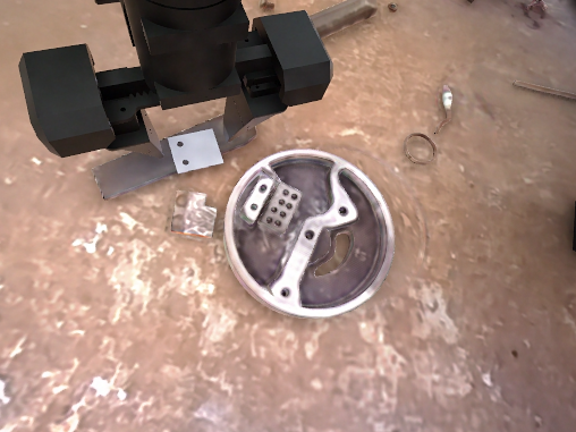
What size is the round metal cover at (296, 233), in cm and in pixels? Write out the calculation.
Real size: about 14.9 cm
Opposite edges: (223, 233), (394, 233)
Size in pixels = 394 - 223 = 171 px
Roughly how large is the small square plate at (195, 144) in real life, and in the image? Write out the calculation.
Real size: about 4.2 cm
Opposite edges: (172, 156), (217, 145)
Size in pixels = sqrt((217 - 172)^2 + (156 - 145)^2) = 46 px
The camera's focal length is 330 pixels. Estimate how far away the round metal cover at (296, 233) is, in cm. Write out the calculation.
Depth = focal length * real size / size in pixels = 330 * 14.9 / 171 = 28.8 cm
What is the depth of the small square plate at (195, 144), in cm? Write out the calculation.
Depth = focal length * real size / size in pixels = 330 * 4.2 / 46 = 30.1 cm
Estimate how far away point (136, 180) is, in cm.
28.9
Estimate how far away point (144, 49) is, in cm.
16.9
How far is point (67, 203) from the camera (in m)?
0.280
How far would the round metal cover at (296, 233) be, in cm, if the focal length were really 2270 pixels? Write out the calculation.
Depth = focal length * real size / size in pixels = 2270 * 14.9 / 171 = 197.8 cm
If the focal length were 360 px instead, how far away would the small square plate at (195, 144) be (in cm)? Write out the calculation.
Depth = focal length * real size / size in pixels = 360 * 4.2 / 46 = 32.9 cm
